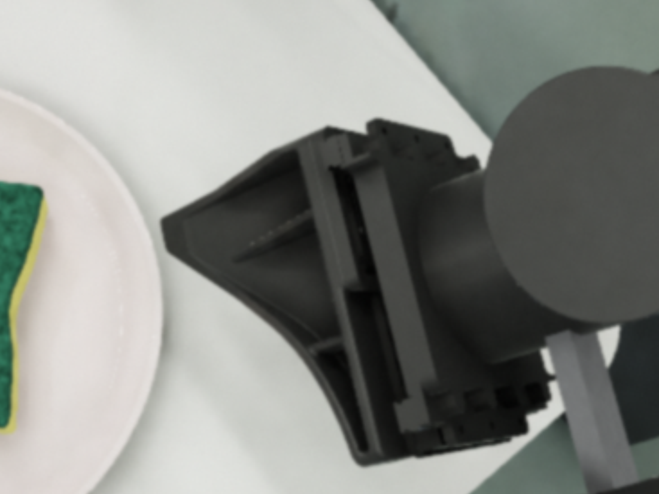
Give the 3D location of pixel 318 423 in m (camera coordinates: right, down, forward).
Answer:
(-0.004, 0.067, 0.522)

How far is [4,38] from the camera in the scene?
1.788ft

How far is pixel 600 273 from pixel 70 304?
0.883 feet

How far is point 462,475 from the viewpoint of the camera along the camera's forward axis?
1.717 ft

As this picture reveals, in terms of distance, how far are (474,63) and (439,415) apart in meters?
1.028

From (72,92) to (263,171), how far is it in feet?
0.474

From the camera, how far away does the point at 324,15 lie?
0.562m

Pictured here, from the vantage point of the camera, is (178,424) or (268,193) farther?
(178,424)

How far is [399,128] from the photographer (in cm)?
42.4

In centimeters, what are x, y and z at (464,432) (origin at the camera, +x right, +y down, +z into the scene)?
(3.9, 5.4, 39.8)

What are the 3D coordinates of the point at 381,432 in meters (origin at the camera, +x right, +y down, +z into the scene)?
(0.015, 0.053, 0.395)

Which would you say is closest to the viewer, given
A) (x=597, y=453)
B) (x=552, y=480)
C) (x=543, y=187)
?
(x=543, y=187)

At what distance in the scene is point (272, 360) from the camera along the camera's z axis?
0.526 metres

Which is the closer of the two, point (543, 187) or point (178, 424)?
point (543, 187)

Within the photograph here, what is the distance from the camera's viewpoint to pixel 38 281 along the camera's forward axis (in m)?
0.520

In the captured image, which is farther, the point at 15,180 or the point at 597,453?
the point at 15,180

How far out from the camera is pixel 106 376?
0.514 metres

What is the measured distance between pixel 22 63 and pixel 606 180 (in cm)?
31.0

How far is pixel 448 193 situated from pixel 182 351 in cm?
16.0

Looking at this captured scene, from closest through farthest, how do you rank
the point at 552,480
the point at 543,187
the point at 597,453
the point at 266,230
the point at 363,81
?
the point at 543,187 → the point at 597,453 → the point at 266,230 → the point at 363,81 → the point at 552,480

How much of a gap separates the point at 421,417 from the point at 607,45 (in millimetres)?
1082

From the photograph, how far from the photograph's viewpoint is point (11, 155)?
53.0 centimetres

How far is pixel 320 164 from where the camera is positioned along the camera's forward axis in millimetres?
407
